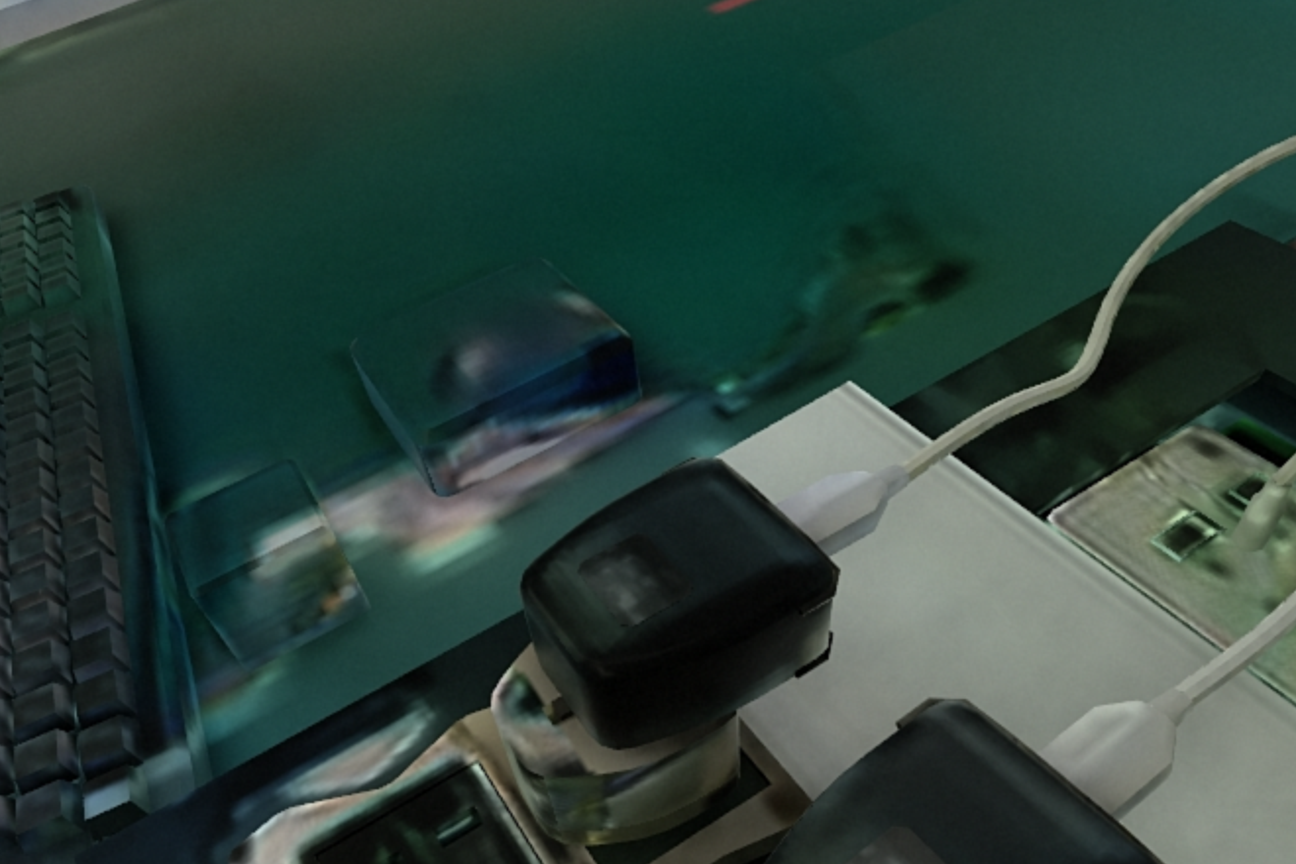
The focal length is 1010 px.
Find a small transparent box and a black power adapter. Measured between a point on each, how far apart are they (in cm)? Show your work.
Small transparent box: pixel (523, 374), depth ≈ 37.1 cm
Black power adapter: pixel (633, 594), depth ≈ 18.0 cm
Gap across the image ≈ 7.9 cm
Depth gap = 37.1 - 18.0 = 19.1 cm
Straight-line distance = √(gap across the image² + depth gap²) = √(7.9² + 19.1²) = 20.7 cm
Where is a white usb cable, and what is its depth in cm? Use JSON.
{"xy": [1187, 209], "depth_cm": 26.6}
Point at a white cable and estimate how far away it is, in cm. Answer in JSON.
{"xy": [1293, 617], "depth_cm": 17.5}
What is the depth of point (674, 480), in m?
0.20
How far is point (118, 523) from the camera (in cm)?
37.1
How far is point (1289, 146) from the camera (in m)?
0.25
